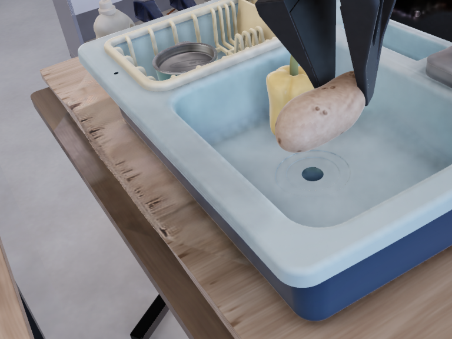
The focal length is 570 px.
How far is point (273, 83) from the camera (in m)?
0.476
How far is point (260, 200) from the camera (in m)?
0.359
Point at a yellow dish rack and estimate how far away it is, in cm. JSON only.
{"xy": [253, 30], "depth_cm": 58.0}
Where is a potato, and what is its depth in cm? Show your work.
Position in the image: (345, 101)
Edges: (275, 137), (363, 94)
Size in pixels = √((363 − 275)² + (137 − 94)²) = 98 px
True size ≈ 6.0 cm
Depth = focal length × true size ÷ size in pixels = 570 × 6.0 ÷ 98 = 34.9 cm
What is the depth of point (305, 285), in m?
0.314
